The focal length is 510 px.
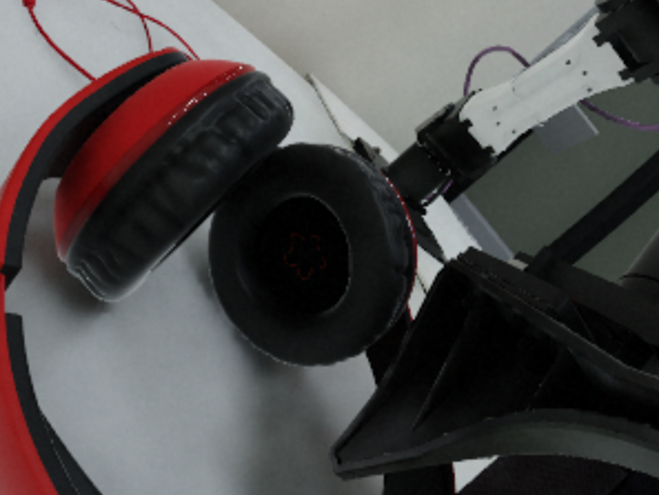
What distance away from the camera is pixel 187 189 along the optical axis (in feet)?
0.385

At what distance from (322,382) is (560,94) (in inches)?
14.22

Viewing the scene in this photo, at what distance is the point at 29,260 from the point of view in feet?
0.476

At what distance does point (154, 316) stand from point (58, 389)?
56mm

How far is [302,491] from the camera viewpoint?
174 millimetres

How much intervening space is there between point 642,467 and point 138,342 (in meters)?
0.152

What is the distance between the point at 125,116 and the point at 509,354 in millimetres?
124

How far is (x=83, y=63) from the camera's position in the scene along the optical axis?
9.91 inches

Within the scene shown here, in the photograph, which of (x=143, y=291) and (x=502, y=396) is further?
(x=143, y=291)

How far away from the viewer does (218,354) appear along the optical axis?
0.193 meters

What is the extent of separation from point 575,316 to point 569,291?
0.023 metres

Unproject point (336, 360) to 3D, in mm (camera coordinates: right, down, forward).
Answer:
(2, 43, 190)

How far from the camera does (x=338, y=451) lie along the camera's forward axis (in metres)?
0.166

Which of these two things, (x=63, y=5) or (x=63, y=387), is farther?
(x=63, y=5)

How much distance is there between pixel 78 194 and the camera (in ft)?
0.390

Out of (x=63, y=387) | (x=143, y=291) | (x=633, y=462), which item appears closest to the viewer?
(x=633, y=462)

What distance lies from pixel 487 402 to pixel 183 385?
0.329 feet

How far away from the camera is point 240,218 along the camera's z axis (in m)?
0.201

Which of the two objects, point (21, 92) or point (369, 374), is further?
point (369, 374)

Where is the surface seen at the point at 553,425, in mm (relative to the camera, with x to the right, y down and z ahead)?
(47, 38, 96)

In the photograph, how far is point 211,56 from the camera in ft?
1.504

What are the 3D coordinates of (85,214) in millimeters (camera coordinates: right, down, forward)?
(-62, -8, 119)

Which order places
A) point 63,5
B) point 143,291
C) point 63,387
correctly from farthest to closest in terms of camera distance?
point 63,5, point 143,291, point 63,387
